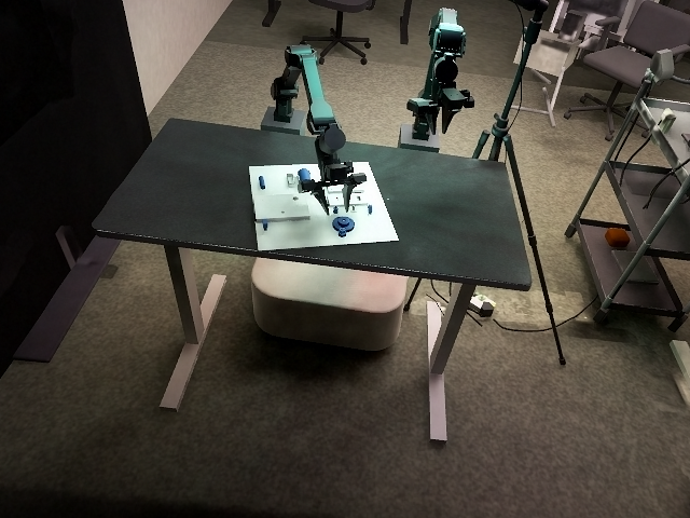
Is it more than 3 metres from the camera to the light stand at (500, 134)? No
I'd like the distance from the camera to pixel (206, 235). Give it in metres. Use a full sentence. From where the picture was taken, pixel (206, 235) is about 1.34 metres away.
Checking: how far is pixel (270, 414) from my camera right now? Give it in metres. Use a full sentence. Pixel (270, 414) appears at a camera distance of 1.93 metres.
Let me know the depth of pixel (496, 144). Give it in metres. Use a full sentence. The camera sees pixel (496, 144) at a depth of 1.70 metres.
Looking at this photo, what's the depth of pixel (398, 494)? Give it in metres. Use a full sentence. Pixel (398, 494) is at a depth of 1.75 metres.
